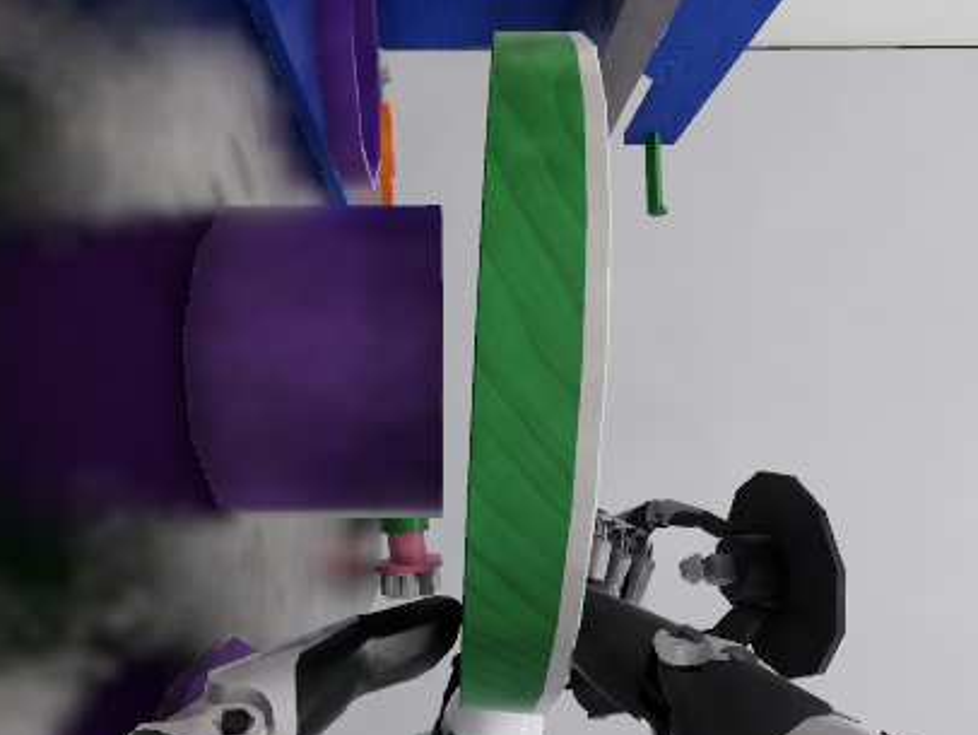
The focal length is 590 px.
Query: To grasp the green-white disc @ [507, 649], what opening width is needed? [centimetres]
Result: 1.6 cm
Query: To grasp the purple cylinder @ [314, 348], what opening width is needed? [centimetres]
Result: 4.6 cm
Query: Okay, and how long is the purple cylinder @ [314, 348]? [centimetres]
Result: 6.5 cm
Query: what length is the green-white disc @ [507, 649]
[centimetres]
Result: 10.5 cm
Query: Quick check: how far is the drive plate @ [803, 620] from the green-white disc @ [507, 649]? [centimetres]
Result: 23.1 cm
